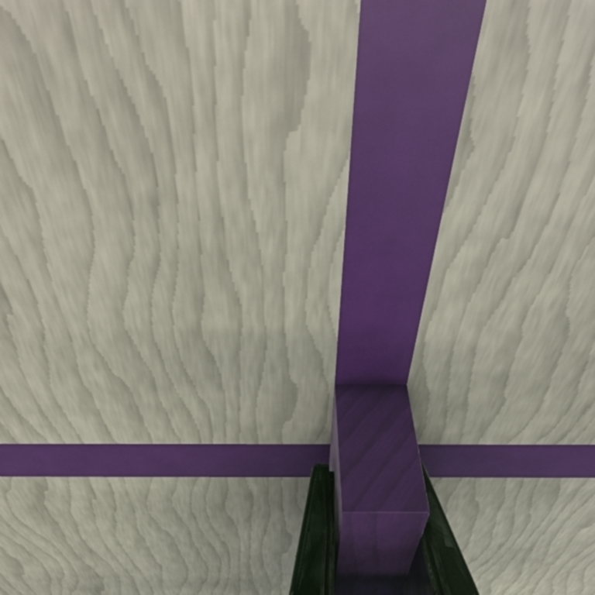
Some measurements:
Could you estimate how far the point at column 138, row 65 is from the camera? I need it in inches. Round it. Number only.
3
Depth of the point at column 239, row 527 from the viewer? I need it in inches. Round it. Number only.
6
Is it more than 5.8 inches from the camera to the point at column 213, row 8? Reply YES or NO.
NO.
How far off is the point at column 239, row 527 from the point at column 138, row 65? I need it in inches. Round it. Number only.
5
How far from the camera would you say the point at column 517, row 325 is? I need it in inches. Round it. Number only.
4
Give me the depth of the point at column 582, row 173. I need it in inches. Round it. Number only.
3
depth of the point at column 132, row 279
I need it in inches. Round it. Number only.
4
